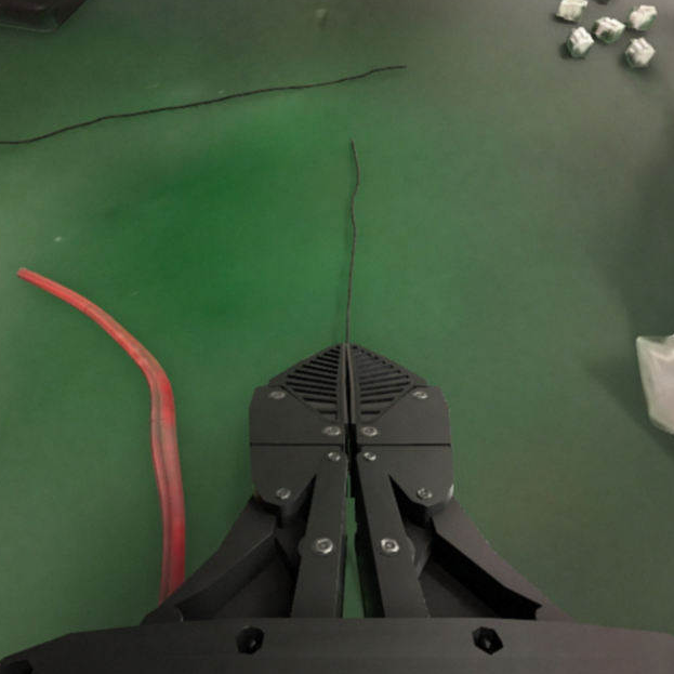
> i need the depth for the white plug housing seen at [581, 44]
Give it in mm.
Its depth is about 294 mm.
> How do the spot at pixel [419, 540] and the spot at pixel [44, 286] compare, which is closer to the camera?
I'd say the spot at pixel [419, 540].
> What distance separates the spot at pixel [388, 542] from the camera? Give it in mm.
Depth: 73 mm.
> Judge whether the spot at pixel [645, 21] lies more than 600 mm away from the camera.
No
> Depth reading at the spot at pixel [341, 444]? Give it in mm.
The camera is 105 mm from the spot at pixel [341, 444].
